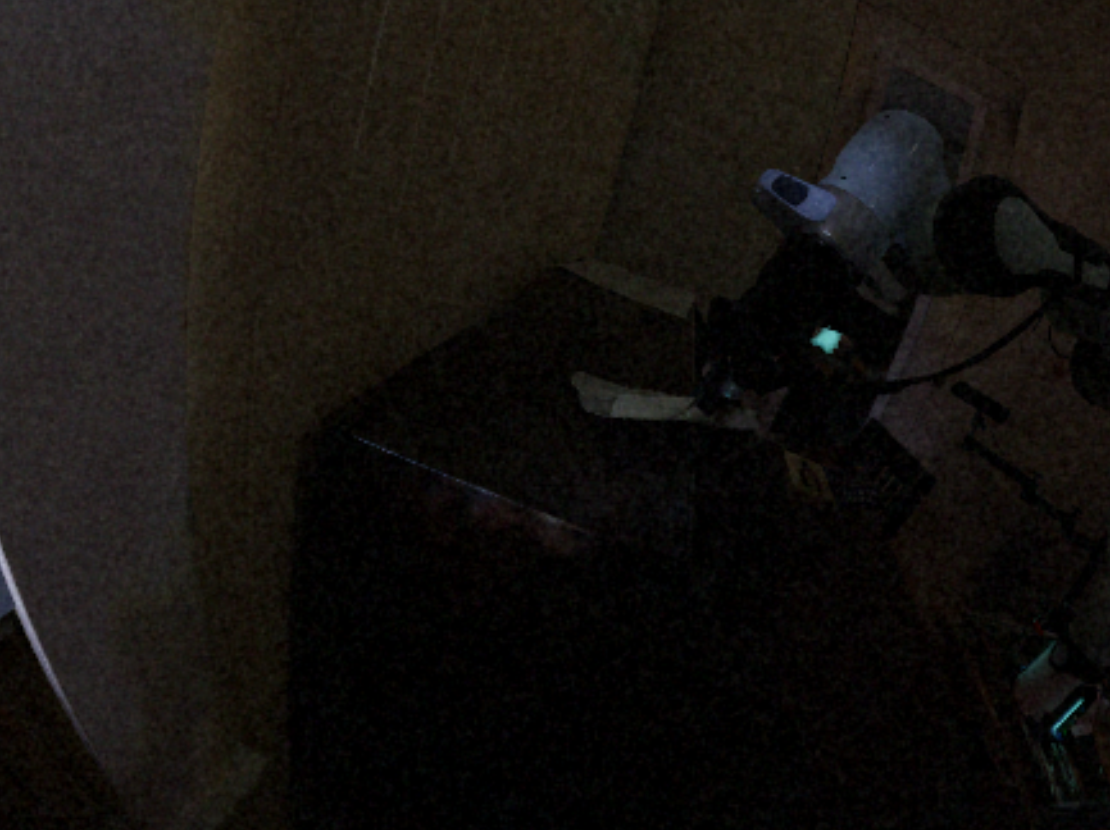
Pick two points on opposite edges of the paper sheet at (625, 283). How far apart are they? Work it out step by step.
Physical size ≈ 26.3 cm
Opposite edges: (570, 263), (692, 307)
Size in pixels = √((692 - 570)² + (307 - 263)²) = 130 px
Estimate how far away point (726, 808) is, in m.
0.40
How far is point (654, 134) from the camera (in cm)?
150.6
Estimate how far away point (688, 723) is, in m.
0.38
